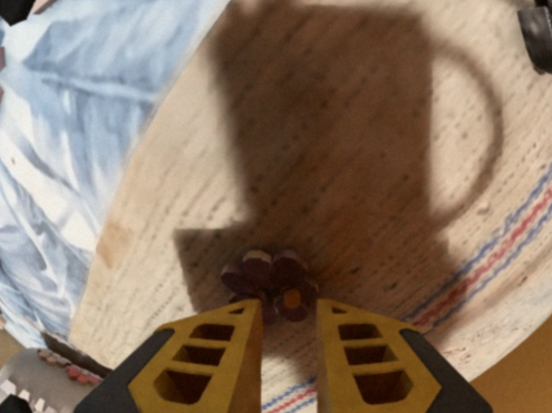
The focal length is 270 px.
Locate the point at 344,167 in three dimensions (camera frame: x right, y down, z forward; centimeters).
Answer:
(2.1, -1.2, 8.2)

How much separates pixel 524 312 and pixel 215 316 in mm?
178

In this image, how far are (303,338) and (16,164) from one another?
167mm

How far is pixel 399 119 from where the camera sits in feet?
0.242

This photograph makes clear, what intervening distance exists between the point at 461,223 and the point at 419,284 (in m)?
0.032

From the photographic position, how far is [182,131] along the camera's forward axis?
8.0 centimetres

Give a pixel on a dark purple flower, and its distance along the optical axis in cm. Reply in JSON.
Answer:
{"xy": [293, 264], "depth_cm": 9.3}

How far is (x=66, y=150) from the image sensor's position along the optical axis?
87 mm

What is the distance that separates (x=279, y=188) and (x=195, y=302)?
0.065 meters

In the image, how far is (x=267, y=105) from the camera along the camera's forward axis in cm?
7.5

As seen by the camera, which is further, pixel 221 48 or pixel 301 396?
pixel 301 396

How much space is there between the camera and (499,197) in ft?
0.266

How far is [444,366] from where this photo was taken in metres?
0.040

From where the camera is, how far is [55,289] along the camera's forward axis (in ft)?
0.412

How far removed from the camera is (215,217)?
9.2cm

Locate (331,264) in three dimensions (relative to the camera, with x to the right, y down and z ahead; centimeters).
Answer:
(2.1, 2.2, 9.8)

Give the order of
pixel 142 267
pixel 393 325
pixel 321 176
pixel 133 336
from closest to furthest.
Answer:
pixel 393 325 → pixel 321 176 → pixel 142 267 → pixel 133 336

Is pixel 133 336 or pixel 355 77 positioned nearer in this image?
pixel 355 77
